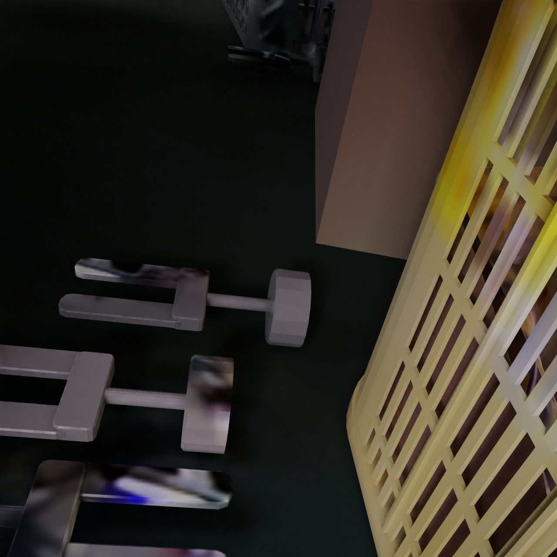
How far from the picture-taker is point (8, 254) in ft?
1.553

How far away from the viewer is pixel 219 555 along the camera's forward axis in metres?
0.274

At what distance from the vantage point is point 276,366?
42.4 centimetres

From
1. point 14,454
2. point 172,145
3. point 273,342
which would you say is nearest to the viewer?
point 14,454

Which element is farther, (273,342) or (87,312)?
(273,342)

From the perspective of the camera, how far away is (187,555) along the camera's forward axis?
0.271 meters

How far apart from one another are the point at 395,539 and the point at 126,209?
394mm

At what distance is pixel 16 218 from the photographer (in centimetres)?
51.5

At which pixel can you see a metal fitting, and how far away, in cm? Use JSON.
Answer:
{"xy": [217, 373], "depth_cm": 33.0}

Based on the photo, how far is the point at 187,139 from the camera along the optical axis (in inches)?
27.64

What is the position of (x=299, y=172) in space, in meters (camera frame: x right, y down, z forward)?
(0.026, -0.131, 0.682)

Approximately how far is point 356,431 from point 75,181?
398 mm

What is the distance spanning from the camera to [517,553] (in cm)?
19.6

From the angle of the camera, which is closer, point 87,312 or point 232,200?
point 87,312

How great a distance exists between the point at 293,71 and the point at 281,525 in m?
0.836

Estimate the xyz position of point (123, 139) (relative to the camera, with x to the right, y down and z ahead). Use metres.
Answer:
(-0.190, -0.171, 0.674)

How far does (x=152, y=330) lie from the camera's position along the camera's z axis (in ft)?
1.416
